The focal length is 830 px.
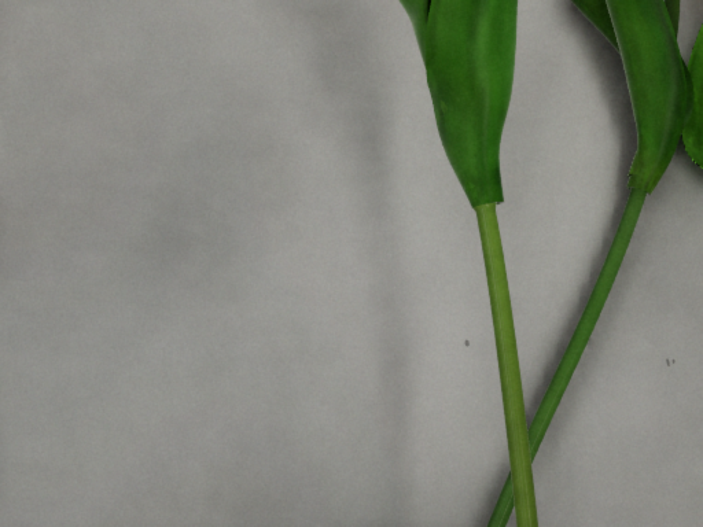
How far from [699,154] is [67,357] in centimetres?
21.2

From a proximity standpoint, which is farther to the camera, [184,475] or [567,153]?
[567,153]

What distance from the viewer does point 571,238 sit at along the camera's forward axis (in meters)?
0.266

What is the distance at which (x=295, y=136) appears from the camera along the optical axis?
27.7cm

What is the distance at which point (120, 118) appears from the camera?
28.0 centimetres

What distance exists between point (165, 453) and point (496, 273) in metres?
0.121

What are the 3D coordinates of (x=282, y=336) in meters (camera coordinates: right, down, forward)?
(-0.022, 0.023, 0.260)

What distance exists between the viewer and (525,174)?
0.892ft

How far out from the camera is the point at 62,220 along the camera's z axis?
0.890 feet

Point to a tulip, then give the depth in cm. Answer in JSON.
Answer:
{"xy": [474, 88], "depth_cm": 19.2}

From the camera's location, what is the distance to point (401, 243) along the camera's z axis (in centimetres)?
26.7

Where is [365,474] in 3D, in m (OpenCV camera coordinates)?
(0.004, 0.063, 0.248)

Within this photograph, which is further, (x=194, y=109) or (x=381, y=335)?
(x=194, y=109)

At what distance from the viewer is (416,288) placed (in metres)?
0.263

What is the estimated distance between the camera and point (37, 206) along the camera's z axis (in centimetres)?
27.3

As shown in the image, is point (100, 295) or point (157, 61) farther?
point (157, 61)

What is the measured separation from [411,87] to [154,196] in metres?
0.094

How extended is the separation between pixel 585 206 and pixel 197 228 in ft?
0.416
